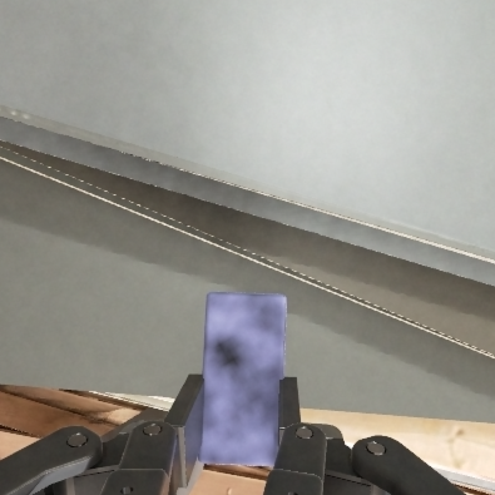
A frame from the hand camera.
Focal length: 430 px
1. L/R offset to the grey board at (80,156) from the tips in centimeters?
8.4 centimeters left
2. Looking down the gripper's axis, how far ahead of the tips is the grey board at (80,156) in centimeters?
6.6 centimeters
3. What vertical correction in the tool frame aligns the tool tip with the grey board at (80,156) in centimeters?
9.3 centimeters up
